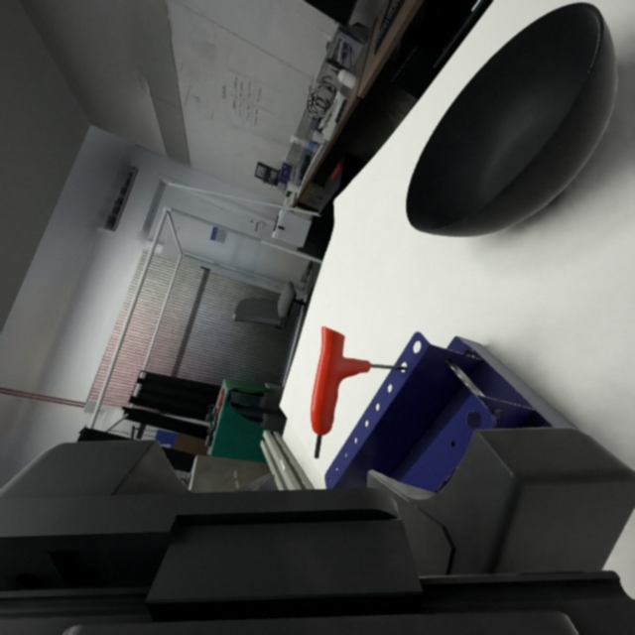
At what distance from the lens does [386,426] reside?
0.784 feet

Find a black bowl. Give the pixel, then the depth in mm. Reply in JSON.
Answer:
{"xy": [482, 139], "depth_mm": 298}

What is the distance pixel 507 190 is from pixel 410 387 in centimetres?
15.4

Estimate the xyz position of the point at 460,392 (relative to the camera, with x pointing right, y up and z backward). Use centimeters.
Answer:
(11.5, -6.0, -22.9)

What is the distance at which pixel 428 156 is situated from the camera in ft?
1.034

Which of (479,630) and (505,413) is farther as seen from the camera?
(505,413)

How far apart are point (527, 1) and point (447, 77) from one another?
108mm

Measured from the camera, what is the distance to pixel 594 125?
0.587 feet

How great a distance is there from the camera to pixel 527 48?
23.5 cm

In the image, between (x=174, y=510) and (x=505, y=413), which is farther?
(x=505, y=413)

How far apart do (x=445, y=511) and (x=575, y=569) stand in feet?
0.070

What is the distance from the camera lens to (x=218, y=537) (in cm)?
3.5

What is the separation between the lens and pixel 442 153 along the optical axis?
0.314 metres

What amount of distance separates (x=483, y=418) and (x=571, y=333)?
0.352 feet

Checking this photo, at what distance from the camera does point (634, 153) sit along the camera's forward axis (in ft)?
0.627

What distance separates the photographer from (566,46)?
0.216 metres

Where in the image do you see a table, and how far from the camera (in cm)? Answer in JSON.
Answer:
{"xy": [318, 481], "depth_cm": 47.8}

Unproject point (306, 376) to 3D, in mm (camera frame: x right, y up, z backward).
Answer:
(-27, -142, -681)

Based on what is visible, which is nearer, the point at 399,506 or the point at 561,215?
the point at 399,506
